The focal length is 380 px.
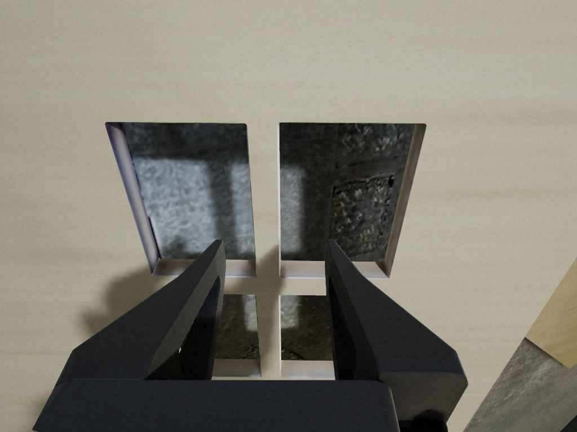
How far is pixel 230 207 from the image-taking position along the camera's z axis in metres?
0.302

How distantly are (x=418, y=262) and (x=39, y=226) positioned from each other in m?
0.200

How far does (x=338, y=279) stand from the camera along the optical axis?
4.86 inches

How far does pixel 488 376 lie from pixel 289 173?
21.0 centimetres

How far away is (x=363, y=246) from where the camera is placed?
0.381 meters

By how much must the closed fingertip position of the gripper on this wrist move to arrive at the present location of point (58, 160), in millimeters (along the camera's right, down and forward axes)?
(-97, -39, 13)

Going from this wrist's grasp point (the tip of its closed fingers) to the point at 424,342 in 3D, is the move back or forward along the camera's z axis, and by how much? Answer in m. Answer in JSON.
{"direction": "back", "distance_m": 0.070}

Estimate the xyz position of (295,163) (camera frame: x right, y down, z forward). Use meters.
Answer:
(0.005, -0.041, 0.296)

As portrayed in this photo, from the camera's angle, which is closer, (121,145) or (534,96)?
(534,96)

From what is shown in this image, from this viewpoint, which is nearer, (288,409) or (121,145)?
(288,409)

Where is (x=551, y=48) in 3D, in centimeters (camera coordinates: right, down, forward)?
(9.6, -6.2, 13.9)

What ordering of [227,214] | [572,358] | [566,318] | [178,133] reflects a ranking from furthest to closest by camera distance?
[572,358] > [566,318] > [227,214] > [178,133]

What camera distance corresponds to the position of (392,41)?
13.8cm

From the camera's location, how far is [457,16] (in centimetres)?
13.3

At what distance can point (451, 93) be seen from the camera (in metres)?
0.150

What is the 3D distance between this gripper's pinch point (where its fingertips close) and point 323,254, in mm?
217

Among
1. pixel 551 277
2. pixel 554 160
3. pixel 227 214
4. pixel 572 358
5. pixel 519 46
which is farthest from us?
pixel 572 358

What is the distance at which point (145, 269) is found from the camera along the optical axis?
0.213 metres

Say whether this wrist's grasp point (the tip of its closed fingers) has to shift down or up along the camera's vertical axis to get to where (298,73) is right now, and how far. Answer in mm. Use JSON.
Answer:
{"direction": "up", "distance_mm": 69}

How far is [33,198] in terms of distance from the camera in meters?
0.183

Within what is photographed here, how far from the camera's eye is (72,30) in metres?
0.137

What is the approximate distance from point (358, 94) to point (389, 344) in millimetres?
101

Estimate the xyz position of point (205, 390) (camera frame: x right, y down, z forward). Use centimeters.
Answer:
(-1.7, 3.5, 7.7)

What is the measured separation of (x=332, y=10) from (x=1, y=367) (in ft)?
1.061

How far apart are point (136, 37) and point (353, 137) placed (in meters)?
0.192

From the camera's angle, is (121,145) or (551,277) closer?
(121,145)
